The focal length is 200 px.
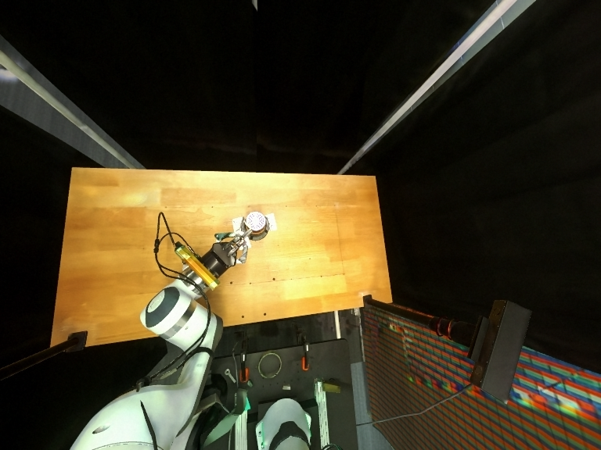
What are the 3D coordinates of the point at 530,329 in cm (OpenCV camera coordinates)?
(66.0, 29.9, 56.7)

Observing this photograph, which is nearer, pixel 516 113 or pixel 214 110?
pixel 516 113

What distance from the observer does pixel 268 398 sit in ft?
2.366

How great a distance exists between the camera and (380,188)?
98.5cm

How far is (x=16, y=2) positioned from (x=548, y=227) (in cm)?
127.4

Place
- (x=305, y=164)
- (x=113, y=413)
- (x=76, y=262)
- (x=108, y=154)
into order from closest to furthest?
(x=113, y=413), (x=76, y=262), (x=305, y=164), (x=108, y=154)

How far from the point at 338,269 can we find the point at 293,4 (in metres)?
0.847

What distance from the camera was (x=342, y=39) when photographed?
581 millimetres

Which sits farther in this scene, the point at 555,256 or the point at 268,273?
the point at 268,273

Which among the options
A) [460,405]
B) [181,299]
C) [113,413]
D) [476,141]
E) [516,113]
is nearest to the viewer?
[113,413]

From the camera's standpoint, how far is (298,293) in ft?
2.600

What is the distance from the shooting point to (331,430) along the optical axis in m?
0.752

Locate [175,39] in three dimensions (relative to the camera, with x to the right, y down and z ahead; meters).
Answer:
(-0.341, -0.508, 0.542)

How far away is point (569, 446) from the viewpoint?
56.9 centimetres

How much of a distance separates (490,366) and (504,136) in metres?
0.574

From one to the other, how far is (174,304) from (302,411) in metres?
0.599

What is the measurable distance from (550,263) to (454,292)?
31.8 centimetres

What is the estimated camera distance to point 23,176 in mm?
592

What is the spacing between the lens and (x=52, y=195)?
26.45 inches

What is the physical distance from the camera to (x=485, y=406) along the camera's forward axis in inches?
30.26

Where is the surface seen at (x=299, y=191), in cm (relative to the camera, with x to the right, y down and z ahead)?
(-0.5, -14.9, 86.8)

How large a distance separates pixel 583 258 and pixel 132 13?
3.900ft

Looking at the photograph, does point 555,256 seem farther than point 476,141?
No
